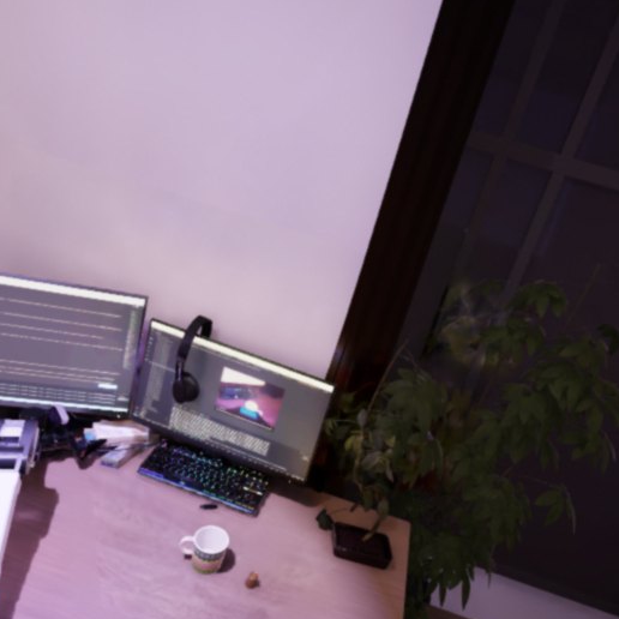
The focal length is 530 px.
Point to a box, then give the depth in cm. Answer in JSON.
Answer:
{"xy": [130, 430], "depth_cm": 157.6}

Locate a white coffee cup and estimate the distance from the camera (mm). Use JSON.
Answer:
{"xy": [212, 541], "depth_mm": 1309}

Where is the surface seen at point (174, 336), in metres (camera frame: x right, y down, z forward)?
(-0.365, 0.075, 1.461)

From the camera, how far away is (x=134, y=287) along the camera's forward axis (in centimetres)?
153.9

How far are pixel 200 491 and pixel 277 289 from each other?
1.962 feet

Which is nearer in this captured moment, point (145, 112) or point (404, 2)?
point (404, 2)

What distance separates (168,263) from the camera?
1489mm

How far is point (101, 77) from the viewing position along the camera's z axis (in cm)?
136.3

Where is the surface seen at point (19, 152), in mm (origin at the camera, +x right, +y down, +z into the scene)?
(-777, -419, 1483)

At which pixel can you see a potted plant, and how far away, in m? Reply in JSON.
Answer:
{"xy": [364, 545], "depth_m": 1.401}

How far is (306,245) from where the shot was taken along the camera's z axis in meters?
1.381

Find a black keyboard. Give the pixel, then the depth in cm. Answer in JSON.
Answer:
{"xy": [211, 472], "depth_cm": 152.1}

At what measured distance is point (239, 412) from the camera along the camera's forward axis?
4.794 feet

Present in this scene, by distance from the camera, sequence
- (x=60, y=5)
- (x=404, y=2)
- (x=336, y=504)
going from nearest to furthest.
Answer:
(x=404, y=2), (x=60, y=5), (x=336, y=504)

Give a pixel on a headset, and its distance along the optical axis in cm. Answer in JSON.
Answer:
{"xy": [182, 388], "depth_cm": 143.1}

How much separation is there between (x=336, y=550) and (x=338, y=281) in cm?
70.8

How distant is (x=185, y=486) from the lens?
1482 mm

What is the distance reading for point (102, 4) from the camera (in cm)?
130.5

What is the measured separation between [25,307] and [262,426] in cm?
68.0

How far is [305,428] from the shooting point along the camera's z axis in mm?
1422

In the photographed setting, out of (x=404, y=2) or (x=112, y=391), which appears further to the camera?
(x=112, y=391)

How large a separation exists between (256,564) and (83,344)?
731 mm
